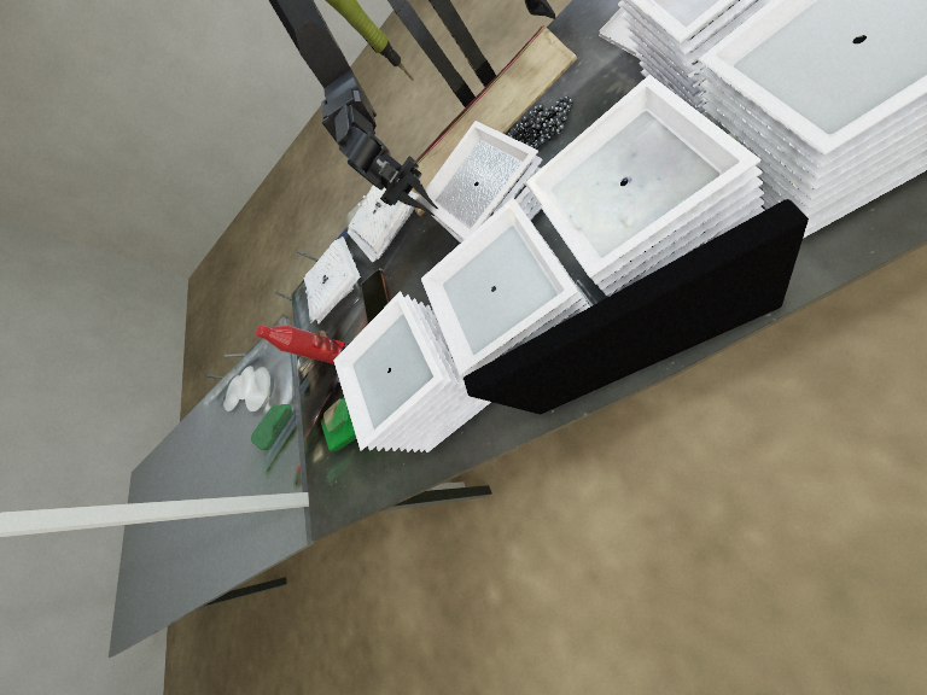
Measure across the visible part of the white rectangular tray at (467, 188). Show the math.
Physical size ≈ 19.9 cm
Edge pixels: (443, 221), (507, 136)
Apparent size = sqrt((507 - 443)^2 + (221 - 136)^2) = 106 px
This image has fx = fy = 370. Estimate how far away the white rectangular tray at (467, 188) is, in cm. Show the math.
Depth = focal length * physical size / apparent size = 370 * 19.9 / 106 = 69.5 cm
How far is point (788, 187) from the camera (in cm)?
43.8
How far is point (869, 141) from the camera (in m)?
0.361
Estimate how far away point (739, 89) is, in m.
0.409
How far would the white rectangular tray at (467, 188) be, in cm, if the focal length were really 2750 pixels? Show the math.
Depth = focal length * physical size / apparent size = 2750 * 19.9 / 106 = 516.3 cm
